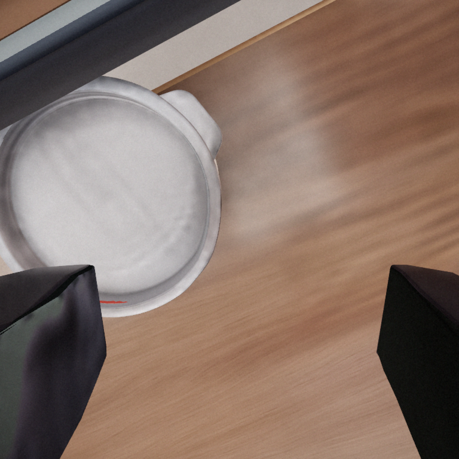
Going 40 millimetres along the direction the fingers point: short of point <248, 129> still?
Yep.
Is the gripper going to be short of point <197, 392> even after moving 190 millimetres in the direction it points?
Nope.
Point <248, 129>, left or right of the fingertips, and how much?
5 millimetres to the right.
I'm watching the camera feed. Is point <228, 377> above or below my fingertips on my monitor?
Below.
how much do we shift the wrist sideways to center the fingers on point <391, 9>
59 millimetres to the right.
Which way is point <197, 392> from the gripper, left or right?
Left.
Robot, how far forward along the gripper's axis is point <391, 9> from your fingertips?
98 millimetres.
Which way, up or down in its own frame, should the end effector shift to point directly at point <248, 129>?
Up.
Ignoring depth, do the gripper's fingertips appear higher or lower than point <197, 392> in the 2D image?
Higher.
